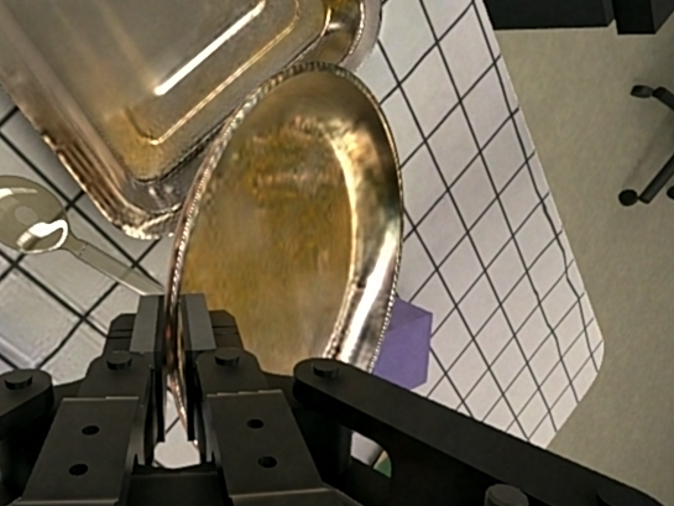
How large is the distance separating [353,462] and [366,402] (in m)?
0.022

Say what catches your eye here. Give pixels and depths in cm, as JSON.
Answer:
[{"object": "clear grey spoon", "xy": [25, 204], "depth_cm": 24.4}]

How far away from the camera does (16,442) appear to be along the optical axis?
0.096 metres

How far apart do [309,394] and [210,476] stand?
0.030 meters

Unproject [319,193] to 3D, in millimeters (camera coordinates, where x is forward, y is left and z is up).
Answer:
(229, 9, 22)

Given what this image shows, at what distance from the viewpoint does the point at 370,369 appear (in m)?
0.258

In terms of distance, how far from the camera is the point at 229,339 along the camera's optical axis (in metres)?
0.135

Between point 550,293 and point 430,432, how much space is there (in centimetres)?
53.8

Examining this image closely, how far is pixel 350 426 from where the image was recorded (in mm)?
104

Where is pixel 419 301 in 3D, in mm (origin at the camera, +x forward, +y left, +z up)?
(474, -55, -37)

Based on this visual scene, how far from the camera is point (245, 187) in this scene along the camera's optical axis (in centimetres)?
18.8

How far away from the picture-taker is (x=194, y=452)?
0.360 metres

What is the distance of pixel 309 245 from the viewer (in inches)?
8.97

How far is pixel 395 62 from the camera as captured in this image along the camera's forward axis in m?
0.384

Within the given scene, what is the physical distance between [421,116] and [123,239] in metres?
0.219
